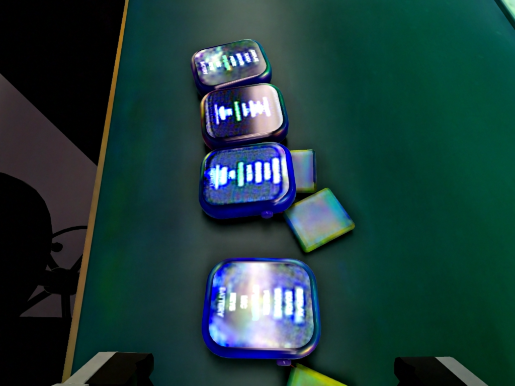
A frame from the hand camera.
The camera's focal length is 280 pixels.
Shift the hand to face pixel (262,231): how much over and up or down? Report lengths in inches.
left: 0.1 and up: 1.4
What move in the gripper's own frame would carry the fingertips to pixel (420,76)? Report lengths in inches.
right: 4.2, up: 5.5 and forward: 4.3
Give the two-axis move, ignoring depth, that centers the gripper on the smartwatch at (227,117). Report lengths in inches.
left: 0.9 and up: 3.9
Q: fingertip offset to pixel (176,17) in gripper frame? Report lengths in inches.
left: 2.8, up: 7.8 and forward: 5.1
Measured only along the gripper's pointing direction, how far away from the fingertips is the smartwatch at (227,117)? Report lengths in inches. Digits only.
2.9
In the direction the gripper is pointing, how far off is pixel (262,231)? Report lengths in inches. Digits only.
2.6
